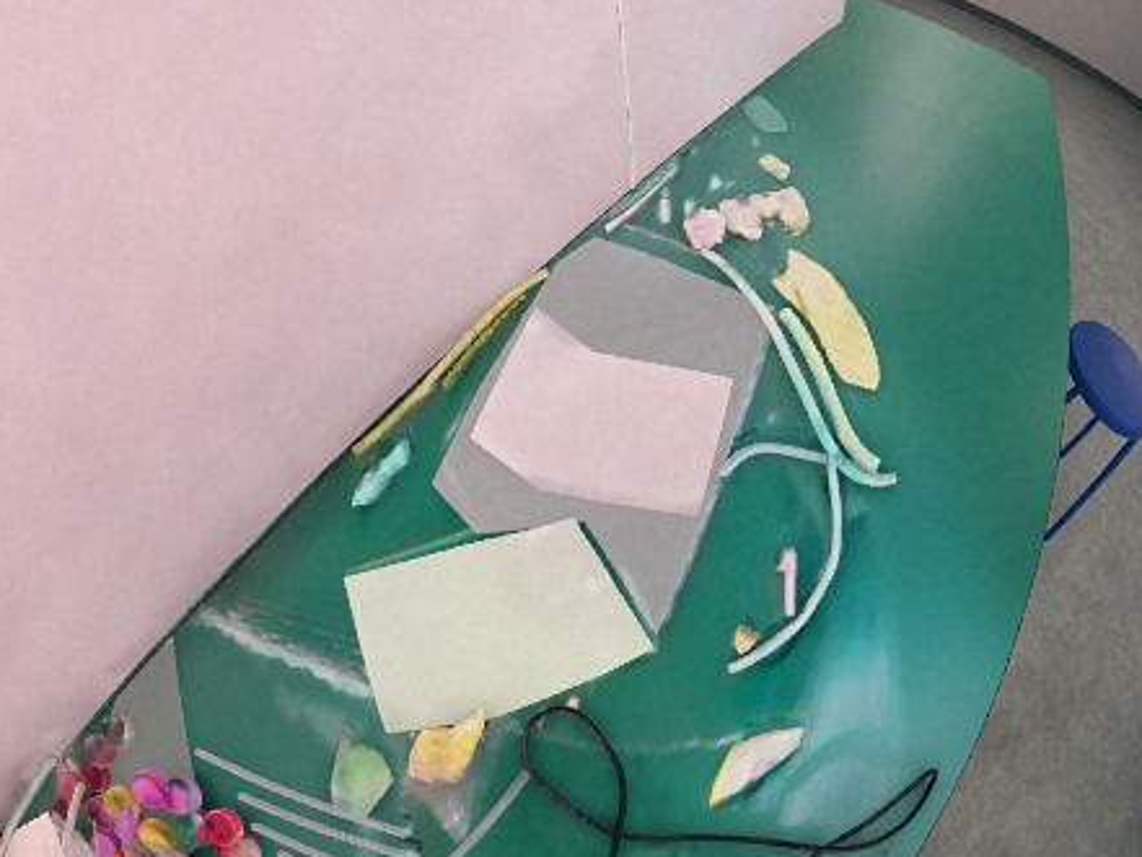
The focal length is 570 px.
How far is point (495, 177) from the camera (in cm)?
46.9
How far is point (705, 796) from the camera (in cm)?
32.0
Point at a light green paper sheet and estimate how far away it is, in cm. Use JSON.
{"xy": [508, 633], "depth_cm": 40.0}
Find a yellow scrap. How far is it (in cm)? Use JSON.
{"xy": [451, 757], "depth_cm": 34.1}
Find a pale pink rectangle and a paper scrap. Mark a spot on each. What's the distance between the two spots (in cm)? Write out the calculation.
Pale pink rectangle: pixel (625, 368), depth ~ 51.0 cm
Paper scrap: pixel (741, 759), depth ~ 32.8 cm
Offset across the image ~ 28.9 cm
Depth offset = 51.0 - 32.8 = 18.2 cm
Straight-line distance = sqrt(offset across the image**2 + depth offset**2) = sqrt(28.9**2 + 18.2**2) = 34.2 cm
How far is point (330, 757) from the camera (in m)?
0.356
